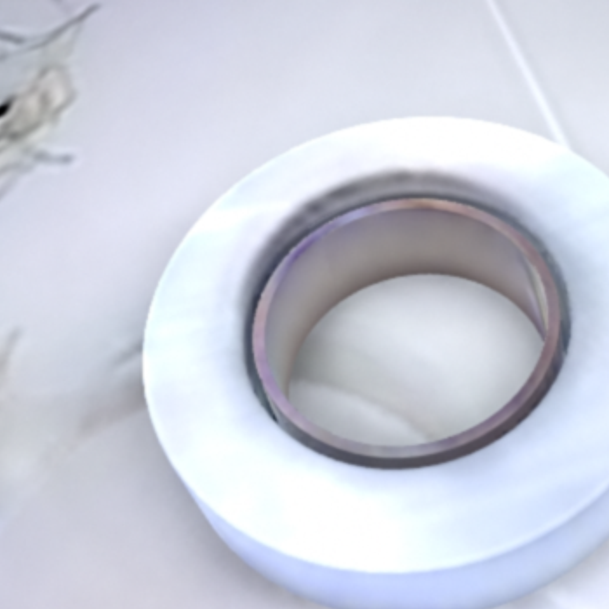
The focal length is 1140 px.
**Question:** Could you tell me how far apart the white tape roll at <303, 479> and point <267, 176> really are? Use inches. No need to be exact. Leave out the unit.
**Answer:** 4

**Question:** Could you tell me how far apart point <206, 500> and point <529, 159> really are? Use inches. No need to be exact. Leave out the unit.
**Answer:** 5

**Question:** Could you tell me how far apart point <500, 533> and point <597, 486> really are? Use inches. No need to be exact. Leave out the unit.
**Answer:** 1

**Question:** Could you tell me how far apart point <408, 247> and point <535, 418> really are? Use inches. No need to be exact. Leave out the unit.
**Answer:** 3

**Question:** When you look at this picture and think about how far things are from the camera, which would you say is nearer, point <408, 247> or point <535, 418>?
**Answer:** point <535, 418>

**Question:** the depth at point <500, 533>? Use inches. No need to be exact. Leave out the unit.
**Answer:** 10

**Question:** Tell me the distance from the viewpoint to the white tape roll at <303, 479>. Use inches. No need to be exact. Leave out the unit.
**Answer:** 11

